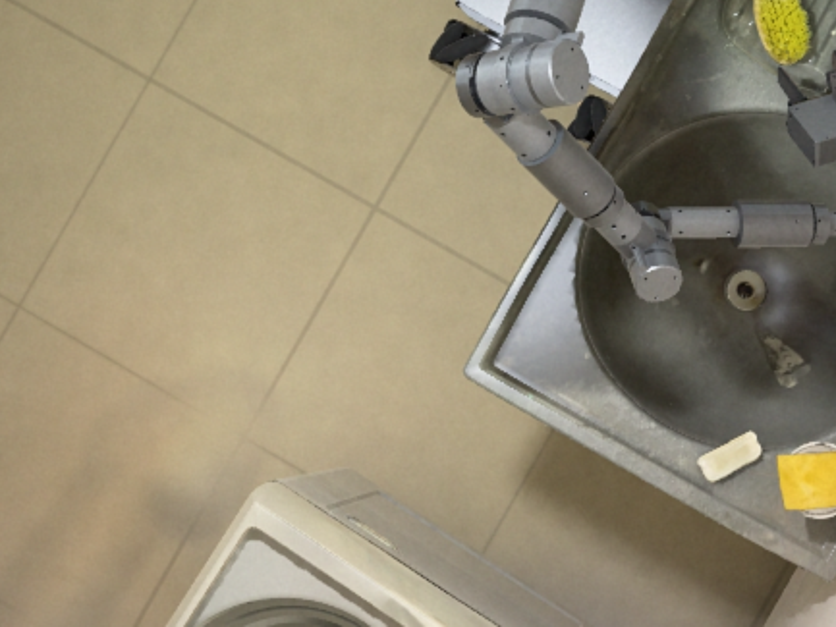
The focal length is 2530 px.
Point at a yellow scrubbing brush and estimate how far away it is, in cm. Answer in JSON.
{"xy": [777, 22], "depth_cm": 348.6}
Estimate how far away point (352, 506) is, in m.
3.789
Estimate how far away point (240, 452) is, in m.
4.297
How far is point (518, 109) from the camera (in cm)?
282.7
